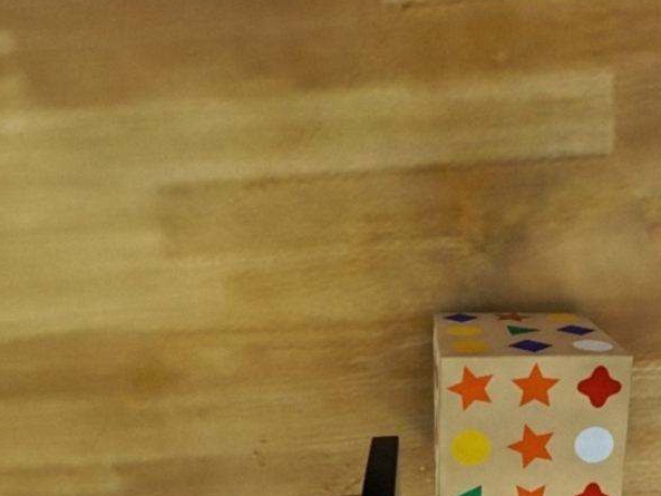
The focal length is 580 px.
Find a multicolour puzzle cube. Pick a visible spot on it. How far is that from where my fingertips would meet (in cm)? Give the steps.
Where the fingertips would meet: pixel (539, 449), depth ~ 16.7 cm
Multicolour puzzle cube: pixel (530, 457), depth ~ 17.6 cm
Forward = object depth - fingertip depth = 17.6 - 16.7 = 0.9 cm
Right of the fingertips ~ -0.1 cm
Down from the fingertips ~ 0.4 cm
Distance = sqrt(forward**2 + right**2 + down**2) = sqrt(0.9**2 + (-0.1)**2 + 0.4**2) = 1.0 cm
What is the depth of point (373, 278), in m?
0.221
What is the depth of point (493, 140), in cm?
20.9
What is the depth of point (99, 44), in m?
0.202
